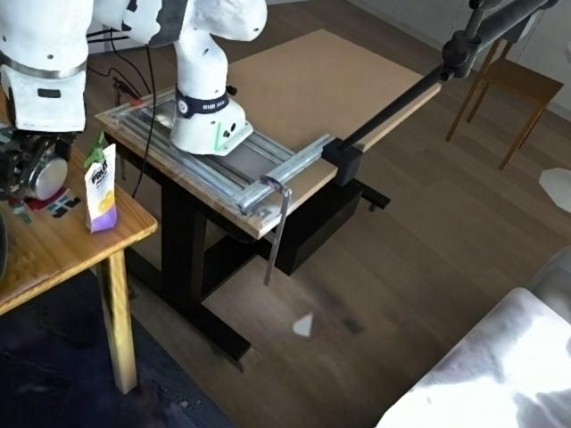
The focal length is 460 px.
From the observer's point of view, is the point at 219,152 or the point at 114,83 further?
the point at 114,83

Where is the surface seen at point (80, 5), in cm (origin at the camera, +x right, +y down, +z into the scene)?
(-19.4, -19.7, 43.1)

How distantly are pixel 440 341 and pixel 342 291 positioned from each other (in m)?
0.414

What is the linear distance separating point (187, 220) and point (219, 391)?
1.920ft

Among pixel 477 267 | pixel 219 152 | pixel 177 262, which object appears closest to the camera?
pixel 219 152

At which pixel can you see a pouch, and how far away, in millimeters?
(98, 185), 580 millimeters

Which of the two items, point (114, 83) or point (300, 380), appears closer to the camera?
point (114, 83)

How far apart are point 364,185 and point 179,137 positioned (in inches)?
50.48

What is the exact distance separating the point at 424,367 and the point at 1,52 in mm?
1596

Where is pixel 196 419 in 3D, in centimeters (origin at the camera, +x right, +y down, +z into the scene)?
(-19.2, 44.6, 98.8)

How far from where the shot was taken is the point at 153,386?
1.022 metres

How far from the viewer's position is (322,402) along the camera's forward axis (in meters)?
1.483

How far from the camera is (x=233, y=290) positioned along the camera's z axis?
5.711 ft

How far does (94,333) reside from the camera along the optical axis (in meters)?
1.086

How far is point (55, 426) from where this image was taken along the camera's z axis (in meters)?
0.928

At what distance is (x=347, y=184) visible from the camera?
6.354ft

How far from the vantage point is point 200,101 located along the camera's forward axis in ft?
3.366

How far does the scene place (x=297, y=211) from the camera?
175.4 cm
